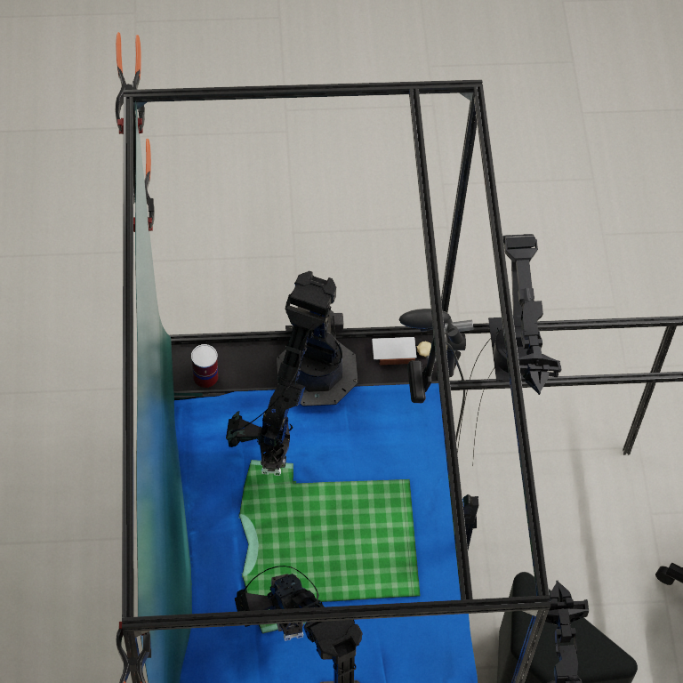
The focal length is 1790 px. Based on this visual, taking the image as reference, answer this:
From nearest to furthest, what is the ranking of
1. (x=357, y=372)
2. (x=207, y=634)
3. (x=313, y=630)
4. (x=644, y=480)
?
(x=313, y=630) < (x=207, y=634) < (x=357, y=372) < (x=644, y=480)

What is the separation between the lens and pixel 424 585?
4.340 m

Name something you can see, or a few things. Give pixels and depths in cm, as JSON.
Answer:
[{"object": "can", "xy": [203, 366], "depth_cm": 451.5}]

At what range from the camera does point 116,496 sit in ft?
17.228

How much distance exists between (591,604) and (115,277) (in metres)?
1.799

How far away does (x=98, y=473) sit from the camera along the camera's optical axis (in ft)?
17.350

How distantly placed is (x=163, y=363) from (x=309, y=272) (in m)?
0.537

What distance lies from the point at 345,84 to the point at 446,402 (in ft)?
2.612

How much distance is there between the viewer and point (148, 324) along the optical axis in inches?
158.68

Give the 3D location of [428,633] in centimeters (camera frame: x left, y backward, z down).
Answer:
(-20.7, -427.6, 69.8)

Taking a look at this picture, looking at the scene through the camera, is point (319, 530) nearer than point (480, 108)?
No

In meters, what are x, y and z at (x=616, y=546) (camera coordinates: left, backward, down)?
(-0.802, -5.220, 0.598)

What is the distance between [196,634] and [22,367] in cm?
149.7

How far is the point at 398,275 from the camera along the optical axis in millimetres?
5688

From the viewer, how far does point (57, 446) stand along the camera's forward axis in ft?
17.487

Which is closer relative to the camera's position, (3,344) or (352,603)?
(352,603)

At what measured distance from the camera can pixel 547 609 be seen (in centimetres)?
324.1

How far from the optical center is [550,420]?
543.2cm
